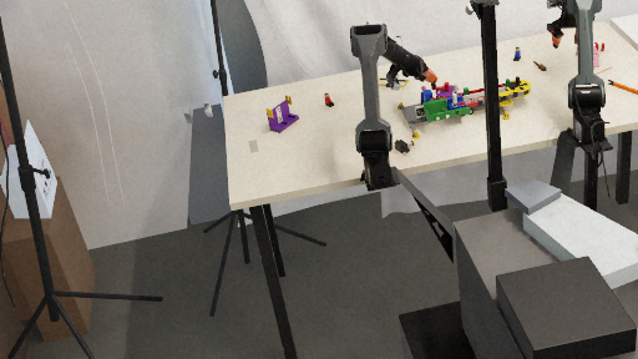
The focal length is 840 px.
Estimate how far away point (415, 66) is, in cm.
256.2
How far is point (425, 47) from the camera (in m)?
3.048
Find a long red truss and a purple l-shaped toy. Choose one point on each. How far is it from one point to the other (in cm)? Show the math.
Long red truss: pixel (470, 96), depth: about 257.3 cm
Purple l-shaped toy: pixel (284, 107), depth: about 274.6 cm
Difference across the image: about 57.5 cm
Depth difference = 274.6 - 257.3 = 17.3 cm
Straight-line distance = sqrt(difference across the image^2 + depth difference^2) = sqrt(57.5^2 + 17.3^2) = 60.0 cm
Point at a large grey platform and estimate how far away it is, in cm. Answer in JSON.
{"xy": [410, 116], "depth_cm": 262.4}
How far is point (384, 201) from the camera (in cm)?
338.6
